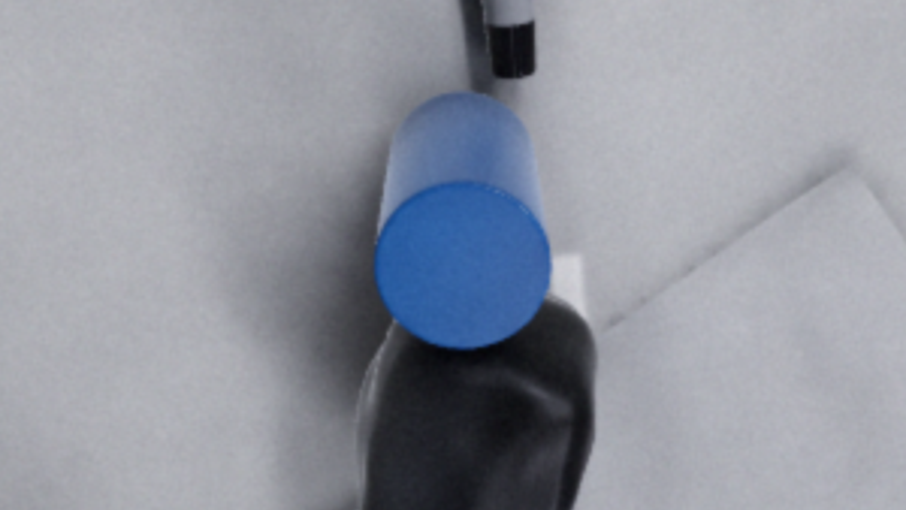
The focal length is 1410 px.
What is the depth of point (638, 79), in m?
0.285
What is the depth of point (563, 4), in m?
0.277
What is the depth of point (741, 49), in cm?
28.3
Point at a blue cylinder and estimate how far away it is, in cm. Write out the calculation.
Pixel: (433, 248)
Edge pixels: (381, 220), (545, 220)
Size in the image = 545 - 381 = 164 px
True size ≈ 2.7 cm
Distance from the camera = focal length · true size / size in the image = 1410 · 2.7 / 164 = 23.2 cm
